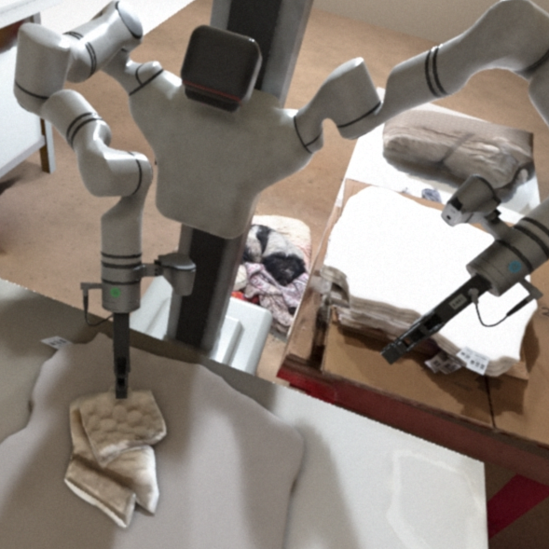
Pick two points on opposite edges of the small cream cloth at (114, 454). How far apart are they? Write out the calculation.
Physical span ≈ 17.1 cm
Endpoints: (110, 518), (119, 399)
Apparent span = √((119 − 110)² + (518 − 399)²) = 119 px
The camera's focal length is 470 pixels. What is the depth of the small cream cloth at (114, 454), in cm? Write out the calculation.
Depth = focal length × physical span / apparent span = 470 × 17.1 / 119 = 67.5 cm
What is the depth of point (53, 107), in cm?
63.4
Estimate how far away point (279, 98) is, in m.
0.955
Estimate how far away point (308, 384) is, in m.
1.078
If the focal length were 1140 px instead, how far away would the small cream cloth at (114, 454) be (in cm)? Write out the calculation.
Depth = focal length × physical span / apparent span = 1140 × 17.1 / 119 = 163.8 cm
